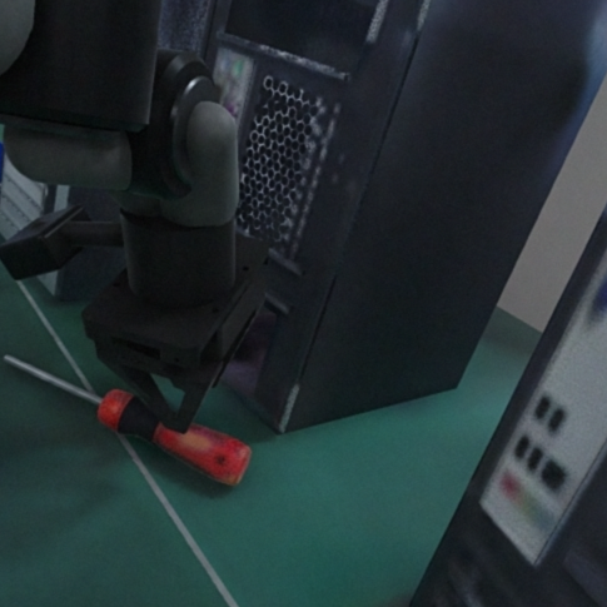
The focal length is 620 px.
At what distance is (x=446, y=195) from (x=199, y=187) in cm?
25.3

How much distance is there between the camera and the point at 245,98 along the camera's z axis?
455mm

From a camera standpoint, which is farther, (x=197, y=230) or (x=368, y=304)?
(x=368, y=304)

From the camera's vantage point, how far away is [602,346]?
0.271 m

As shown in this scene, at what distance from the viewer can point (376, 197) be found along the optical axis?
41.3 centimetres

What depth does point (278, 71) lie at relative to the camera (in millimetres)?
432

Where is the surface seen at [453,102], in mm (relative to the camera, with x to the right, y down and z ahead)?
(97, -132, 417)

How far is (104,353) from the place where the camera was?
0.321m

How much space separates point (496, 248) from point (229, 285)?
0.302 meters

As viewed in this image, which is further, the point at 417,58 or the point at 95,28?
the point at 417,58

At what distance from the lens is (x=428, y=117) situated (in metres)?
0.408

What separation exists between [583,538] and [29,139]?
0.264m

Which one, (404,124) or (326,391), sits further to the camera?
(326,391)

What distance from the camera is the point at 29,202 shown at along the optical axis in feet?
1.883

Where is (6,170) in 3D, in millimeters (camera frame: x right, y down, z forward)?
(-303, -136, 610)

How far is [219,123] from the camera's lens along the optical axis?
233 mm

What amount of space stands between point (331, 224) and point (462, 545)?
20.6 cm
